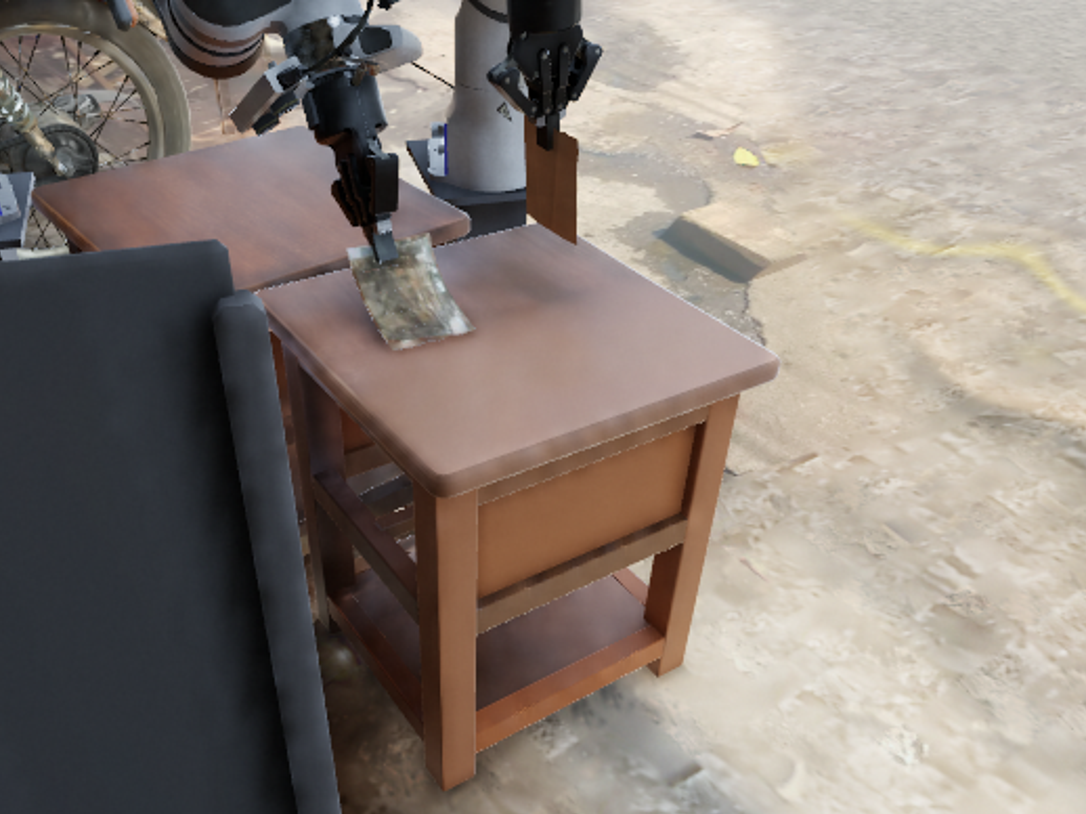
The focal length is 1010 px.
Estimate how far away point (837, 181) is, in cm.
256.2
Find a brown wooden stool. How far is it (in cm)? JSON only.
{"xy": [571, 485], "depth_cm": 100.4}
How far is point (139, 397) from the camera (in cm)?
44.0
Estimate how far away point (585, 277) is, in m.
1.137
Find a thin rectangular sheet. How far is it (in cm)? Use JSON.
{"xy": [414, 296], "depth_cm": 104.1}
